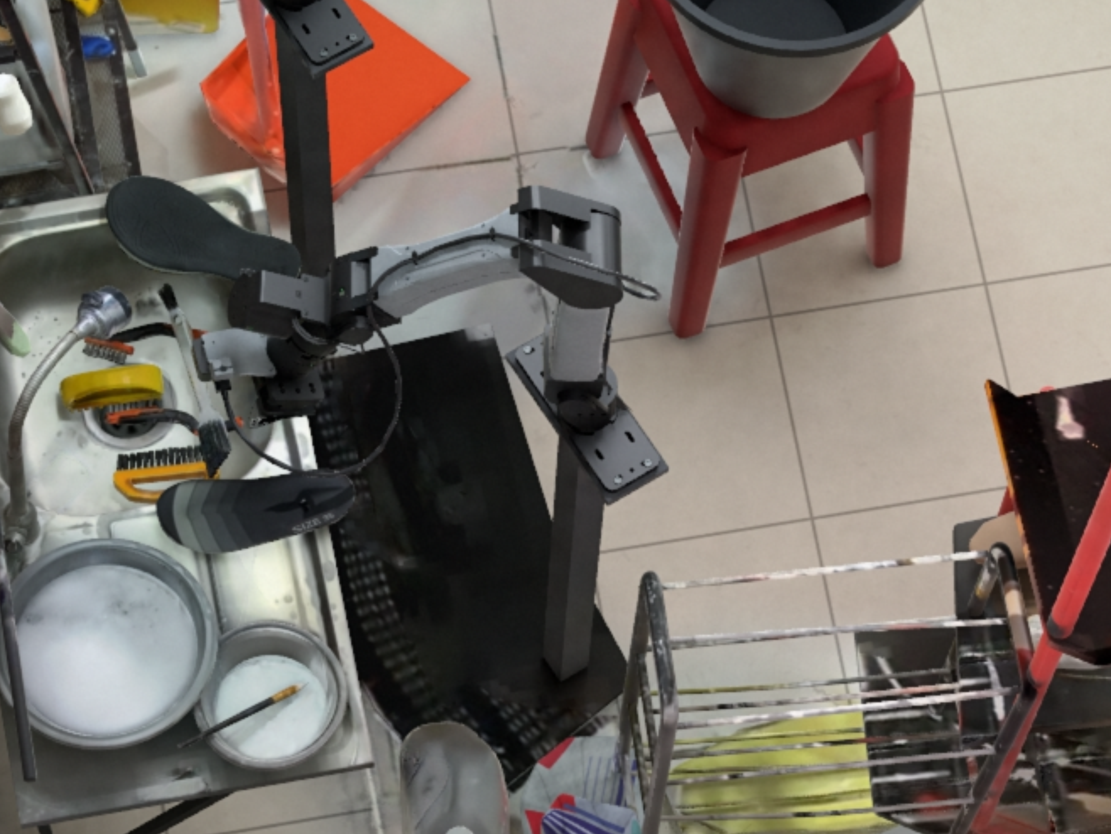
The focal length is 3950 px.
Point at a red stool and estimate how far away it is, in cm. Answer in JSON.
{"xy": [635, 63], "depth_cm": 507.5}
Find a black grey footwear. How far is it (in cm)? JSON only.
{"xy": [206, 522], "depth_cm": 427.5}
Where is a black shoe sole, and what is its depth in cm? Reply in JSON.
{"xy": [169, 230], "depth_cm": 438.4}
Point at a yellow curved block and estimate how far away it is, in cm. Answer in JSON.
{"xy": [135, 377], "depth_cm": 442.8}
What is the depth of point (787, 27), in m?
4.874
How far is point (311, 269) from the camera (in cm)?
513.9
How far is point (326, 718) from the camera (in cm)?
418.4
